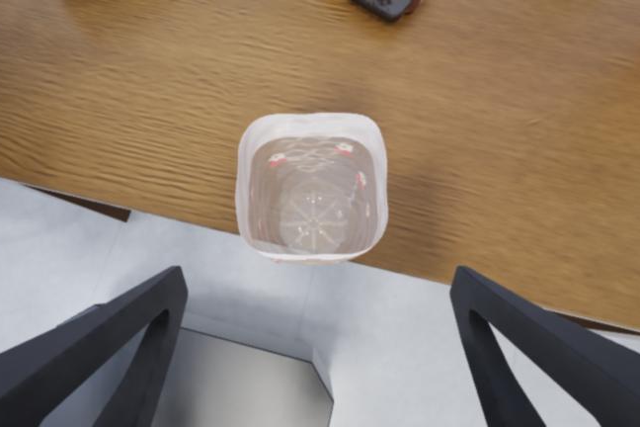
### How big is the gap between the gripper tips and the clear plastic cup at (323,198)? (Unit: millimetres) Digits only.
124

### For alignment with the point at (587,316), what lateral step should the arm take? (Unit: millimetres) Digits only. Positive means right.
182

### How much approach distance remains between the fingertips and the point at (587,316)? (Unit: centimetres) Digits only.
6.3

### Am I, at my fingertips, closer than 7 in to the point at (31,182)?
no

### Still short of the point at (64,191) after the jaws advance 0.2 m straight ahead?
no

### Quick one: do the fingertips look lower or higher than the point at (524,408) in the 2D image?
higher

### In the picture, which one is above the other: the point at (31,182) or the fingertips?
the point at (31,182)

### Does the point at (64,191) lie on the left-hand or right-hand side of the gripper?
left

